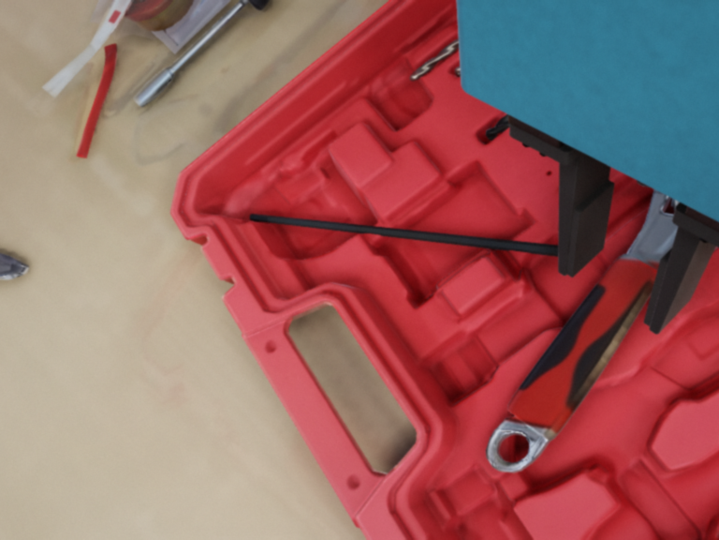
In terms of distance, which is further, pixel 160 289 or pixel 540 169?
pixel 160 289

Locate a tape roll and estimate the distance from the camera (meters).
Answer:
(130, 12), 0.447 meters

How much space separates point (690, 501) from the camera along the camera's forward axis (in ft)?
0.978

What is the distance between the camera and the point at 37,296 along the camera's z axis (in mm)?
465

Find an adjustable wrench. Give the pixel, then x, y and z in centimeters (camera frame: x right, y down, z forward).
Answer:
(540, 412), at (7.9, 6.2, 30.5)

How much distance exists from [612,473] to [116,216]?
33.2cm

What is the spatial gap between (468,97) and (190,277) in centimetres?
19.5

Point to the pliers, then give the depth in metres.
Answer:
(3, 264), 0.470 metres

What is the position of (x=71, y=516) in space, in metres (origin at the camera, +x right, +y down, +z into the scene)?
(-0.169, 0.145, 0.419)

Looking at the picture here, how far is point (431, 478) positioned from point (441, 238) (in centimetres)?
11.6

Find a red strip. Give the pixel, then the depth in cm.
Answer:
(109,53), 48.8 cm

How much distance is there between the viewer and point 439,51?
382 millimetres

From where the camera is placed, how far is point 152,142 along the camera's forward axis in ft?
1.514

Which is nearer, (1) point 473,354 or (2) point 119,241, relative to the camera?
(1) point 473,354

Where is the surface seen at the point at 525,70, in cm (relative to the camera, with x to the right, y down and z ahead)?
(5.4, -6.5, 22.7)

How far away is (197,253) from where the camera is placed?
16.94 inches

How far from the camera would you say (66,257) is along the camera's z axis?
0.464m

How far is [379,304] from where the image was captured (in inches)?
14.14

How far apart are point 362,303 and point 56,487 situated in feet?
0.760

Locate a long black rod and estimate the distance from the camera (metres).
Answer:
[401, 232], 0.364 metres

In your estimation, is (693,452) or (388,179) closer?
(693,452)

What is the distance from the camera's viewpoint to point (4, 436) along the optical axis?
1.473ft
